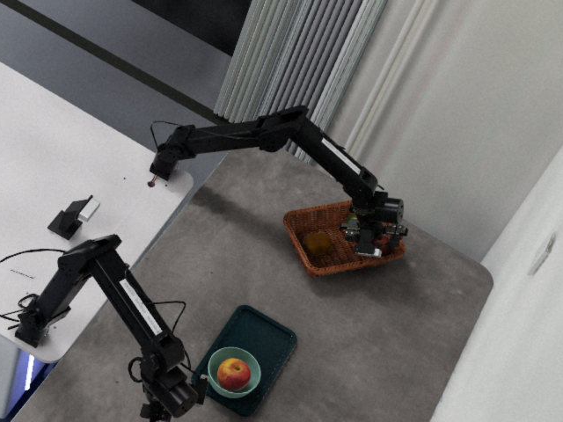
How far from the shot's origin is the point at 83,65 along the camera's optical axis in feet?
13.656

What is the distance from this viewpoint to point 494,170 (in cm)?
356.9

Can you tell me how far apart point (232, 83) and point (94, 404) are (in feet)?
5.927

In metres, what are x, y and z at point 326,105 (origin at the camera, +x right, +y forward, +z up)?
(0.155, 3.928, 0.360)

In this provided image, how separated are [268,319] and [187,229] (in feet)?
1.038

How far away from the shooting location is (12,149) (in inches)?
111.43

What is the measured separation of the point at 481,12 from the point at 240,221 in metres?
0.951

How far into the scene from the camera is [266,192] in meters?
3.000

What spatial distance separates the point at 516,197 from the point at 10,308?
1717mm

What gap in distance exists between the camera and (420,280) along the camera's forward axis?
296.0 cm

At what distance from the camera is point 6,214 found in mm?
2703

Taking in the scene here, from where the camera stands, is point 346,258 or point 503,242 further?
point 503,242

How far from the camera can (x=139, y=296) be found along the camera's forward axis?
2.150 meters

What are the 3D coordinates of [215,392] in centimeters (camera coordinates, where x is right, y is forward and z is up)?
(-14.9, 256.8, -40.7)

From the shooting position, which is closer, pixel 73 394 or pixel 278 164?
pixel 73 394

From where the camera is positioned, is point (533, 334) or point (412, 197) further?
point (412, 197)

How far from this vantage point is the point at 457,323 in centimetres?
290.3
